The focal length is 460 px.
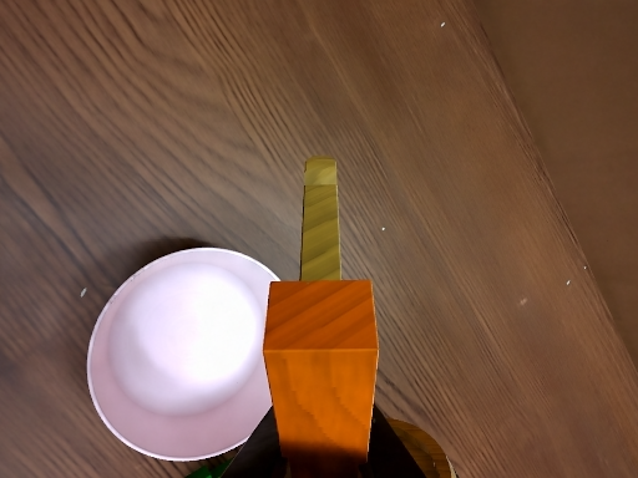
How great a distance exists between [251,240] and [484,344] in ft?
0.809

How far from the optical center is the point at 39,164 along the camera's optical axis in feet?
0.856

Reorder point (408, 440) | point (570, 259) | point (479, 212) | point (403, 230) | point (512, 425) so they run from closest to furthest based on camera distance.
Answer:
point (408, 440)
point (403, 230)
point (479, 212)
point (512, 425)
point (570, 259)

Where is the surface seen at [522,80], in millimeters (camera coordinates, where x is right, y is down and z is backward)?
(186, -145, -420)

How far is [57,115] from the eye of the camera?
0.264m

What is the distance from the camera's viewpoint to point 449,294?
0.405 m

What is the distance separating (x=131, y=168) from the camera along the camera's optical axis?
283mm

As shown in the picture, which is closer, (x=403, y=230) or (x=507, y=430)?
(x=403, y=230)

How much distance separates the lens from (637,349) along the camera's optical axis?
0.519 m

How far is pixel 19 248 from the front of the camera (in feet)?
0.845

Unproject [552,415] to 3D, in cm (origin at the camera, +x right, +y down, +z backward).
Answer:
(24.1, 18.2, -47.4)

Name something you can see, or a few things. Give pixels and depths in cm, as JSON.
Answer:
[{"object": "paddle", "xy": [318, 387], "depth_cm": 5.1}]

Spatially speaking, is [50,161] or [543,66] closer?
[50,161]

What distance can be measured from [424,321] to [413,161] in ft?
0.449

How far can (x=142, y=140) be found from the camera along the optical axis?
11.25 inches

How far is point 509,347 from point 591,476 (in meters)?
0.207

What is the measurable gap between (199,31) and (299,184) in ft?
0.396

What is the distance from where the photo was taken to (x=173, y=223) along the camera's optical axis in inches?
11.64
